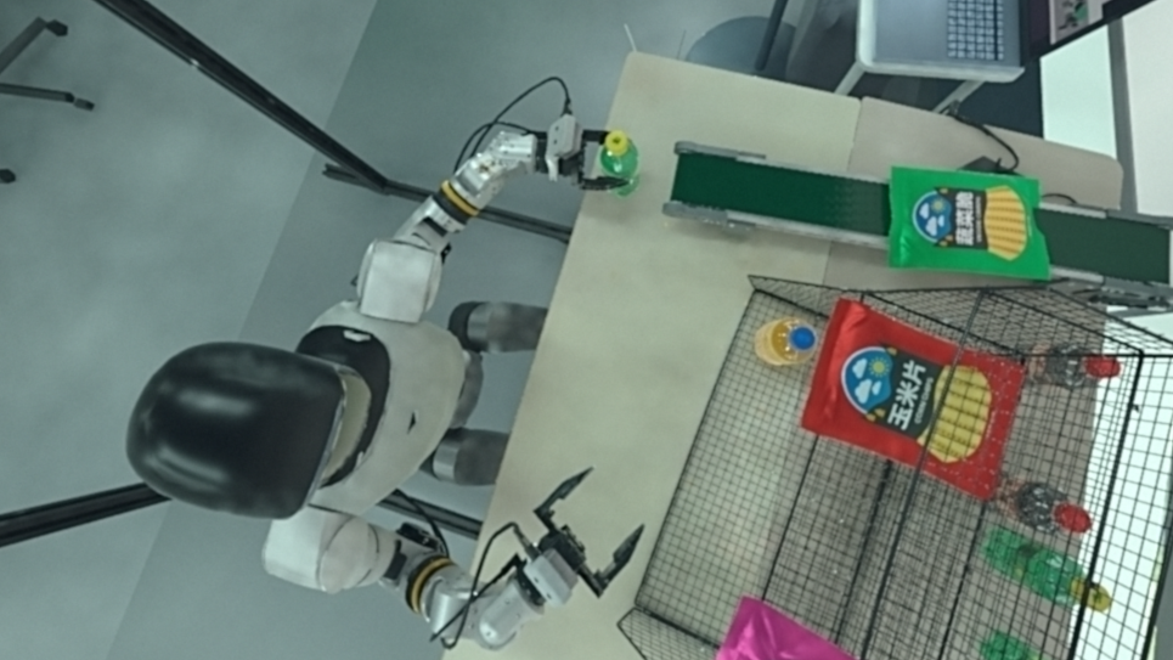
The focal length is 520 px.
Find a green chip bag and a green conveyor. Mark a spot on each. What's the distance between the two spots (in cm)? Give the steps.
Green chip bag: at (960, 210), depth ≈ 72.0 cm
Green conveyor: at (709, 184), depth ≈ 78.2 cm
Gap in the image plane ≈ 34.0 cm
Depth gap = 78.2 − 72.0 = 6.2 cm
Straight-line distance = √(gap in the image plane² + depth gap²) = √(34.0² + 6.2²) = 34.6 cm
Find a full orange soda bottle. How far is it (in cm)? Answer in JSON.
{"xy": [778, 348], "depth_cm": 67.1}
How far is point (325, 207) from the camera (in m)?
1.749
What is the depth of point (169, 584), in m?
1.542
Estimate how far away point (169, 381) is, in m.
0.335
